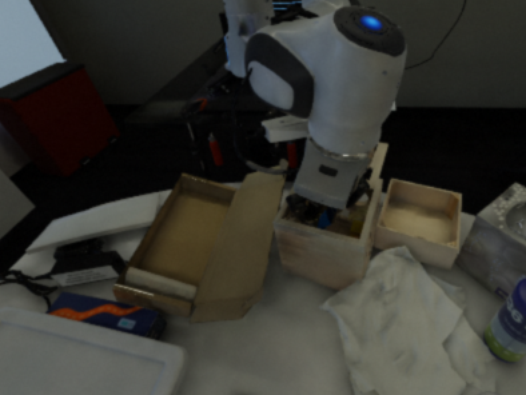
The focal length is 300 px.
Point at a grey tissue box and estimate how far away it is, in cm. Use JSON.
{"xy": [510, 232], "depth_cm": 41.9}
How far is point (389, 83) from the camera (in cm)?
27.6
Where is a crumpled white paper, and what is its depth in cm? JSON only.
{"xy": [397, 303], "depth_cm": 46.7}
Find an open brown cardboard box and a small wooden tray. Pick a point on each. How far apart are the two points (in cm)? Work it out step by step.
Open brown cardboard box: pixel (192, 226), depth: about 61.7 cm
Small wooden tray: pixel (403, 224), depth: about 59.9 cm
Offset in the image plane: about 42.4 cm
Depth offset = 61.7 - 59.9 = 1.8 cm
Total distance = sqrt(offset in the image plane^2 + depth offset^2) = sqrt(42.4^2 + 1.8^2) = 42.4 cm
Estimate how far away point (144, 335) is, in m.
0.440
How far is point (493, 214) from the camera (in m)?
0.445
